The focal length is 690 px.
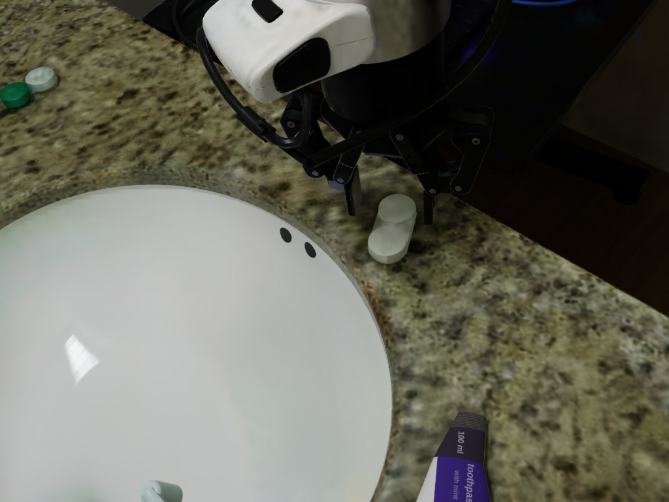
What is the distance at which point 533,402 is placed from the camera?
1.455ft

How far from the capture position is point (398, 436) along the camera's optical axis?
0.439 metres

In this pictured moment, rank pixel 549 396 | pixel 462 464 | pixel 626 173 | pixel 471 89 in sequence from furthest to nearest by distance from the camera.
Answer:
pixel 626 173 → pixel 471 89 → pixel 549 396 → pixel 462 464

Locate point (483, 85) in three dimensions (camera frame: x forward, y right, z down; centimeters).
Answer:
(81.8, 17.8, -19.8)

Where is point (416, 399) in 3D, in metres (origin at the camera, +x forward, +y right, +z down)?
(0.453, 0.054, 0.098)

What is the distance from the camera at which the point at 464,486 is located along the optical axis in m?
0.397

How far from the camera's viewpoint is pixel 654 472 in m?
0.408

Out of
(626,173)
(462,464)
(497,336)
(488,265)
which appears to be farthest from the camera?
(626,173)

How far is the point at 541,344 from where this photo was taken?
0.468 metres

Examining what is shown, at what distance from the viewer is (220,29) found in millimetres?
349

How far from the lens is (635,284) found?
1.495 meters

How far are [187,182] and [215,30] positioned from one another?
28.6 centimetres

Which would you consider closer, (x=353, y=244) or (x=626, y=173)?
(x=353, y=244)

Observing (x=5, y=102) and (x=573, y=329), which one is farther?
(x=5, y=102)

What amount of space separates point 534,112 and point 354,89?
45.2 centimetres

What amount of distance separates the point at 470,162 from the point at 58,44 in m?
0.535

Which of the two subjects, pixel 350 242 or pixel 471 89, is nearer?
pixel 350 242

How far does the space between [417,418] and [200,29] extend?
27.2cm

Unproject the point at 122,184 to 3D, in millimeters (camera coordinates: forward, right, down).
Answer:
(636, -196, -62)

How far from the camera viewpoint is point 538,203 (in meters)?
1.665

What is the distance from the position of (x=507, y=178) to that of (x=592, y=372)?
1.329 meters

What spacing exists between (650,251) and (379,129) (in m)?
1.338

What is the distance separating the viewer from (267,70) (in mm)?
328
